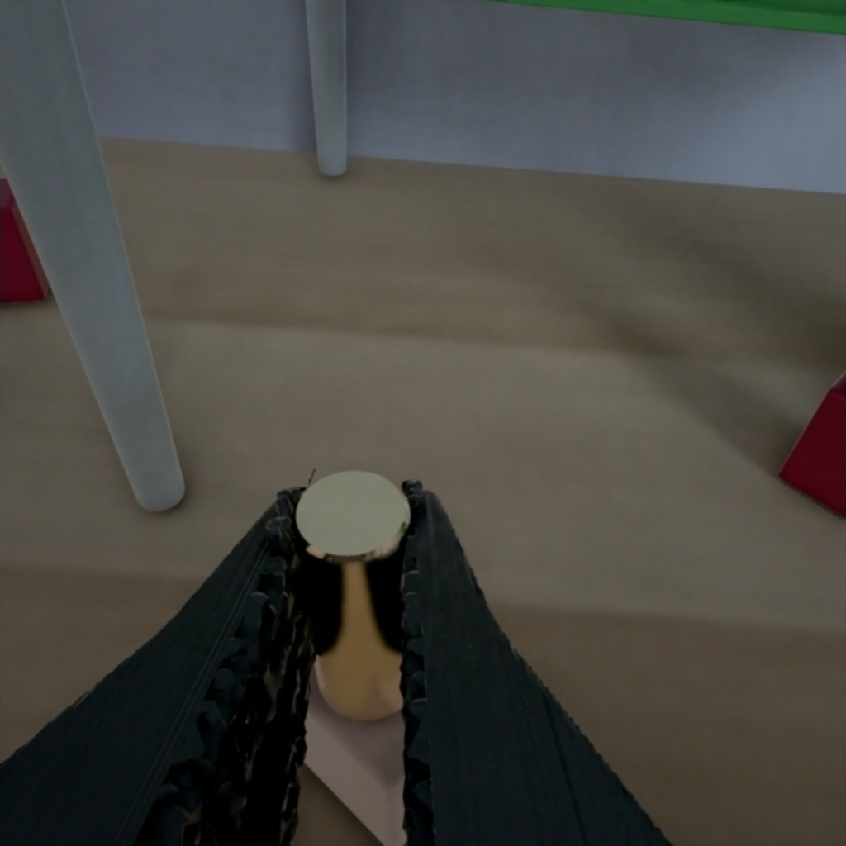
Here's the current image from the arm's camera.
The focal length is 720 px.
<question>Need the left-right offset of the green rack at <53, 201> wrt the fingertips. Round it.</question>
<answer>Around 5 centimetres to the left.</answer>
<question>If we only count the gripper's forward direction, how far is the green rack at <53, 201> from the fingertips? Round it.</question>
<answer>Still 4 centimetres.</answer>
